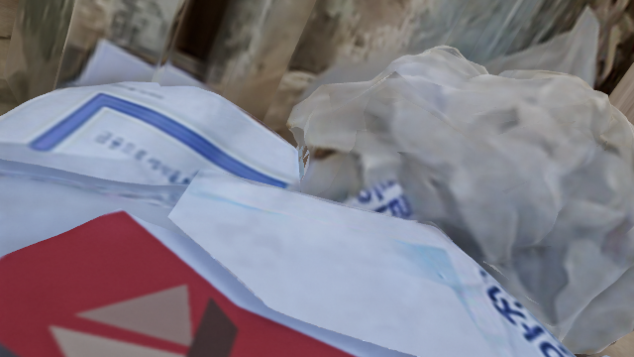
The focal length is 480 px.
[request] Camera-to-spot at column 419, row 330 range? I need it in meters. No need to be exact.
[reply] Around 0.18 meters.
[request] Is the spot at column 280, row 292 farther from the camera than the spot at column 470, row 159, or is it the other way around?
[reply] The spot at column 470, row 159.
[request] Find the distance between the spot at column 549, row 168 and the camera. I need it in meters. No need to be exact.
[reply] Around 0.26 meters.
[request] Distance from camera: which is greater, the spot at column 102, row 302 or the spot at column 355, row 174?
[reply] The spot at column 355, row 174.
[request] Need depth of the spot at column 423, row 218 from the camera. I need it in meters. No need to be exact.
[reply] Around 0.27 meters.
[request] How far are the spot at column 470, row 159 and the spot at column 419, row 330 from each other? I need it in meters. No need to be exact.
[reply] Around 0.11 meters.
